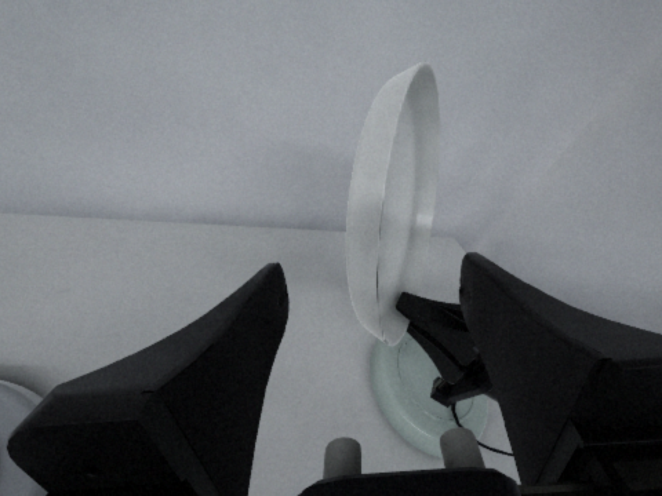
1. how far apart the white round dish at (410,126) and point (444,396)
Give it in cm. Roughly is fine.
24 cm
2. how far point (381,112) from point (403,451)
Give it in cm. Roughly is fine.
36 cm
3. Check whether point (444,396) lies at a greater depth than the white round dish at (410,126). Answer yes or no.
Yes
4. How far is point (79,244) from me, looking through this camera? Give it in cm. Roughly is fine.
41 cm
